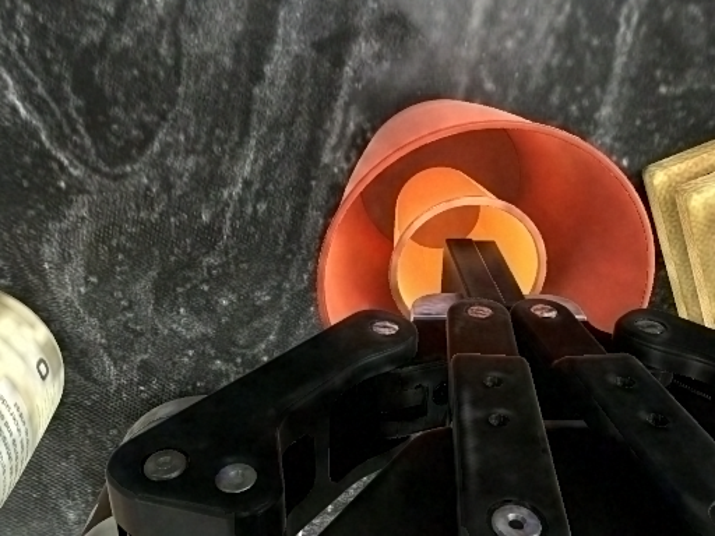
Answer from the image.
What's the distance to the spot at pixel (x=166, y=355) from the camera position (inches)? Tell me briefly. I'd say 10 inches.
Now find how far the spot at pixel (x=166, y=355) is from the spot at pixel (x=70, y=24). (in inches) Tell me briefly. Estimated: 5 inches.
If you measured straight from the spot at pixel (x=630, y=258) to the spot at pixel (x=492, y=182) with a ruler, what would you get (inches)? Tell me briefly. roughly 3 inches
I'd like to know the distance between the spot at pixel (x=606, y=450) and the spot at pixel (x=636, y=293). (in inches) Tell me briefly. About 3 inches, straight-line.
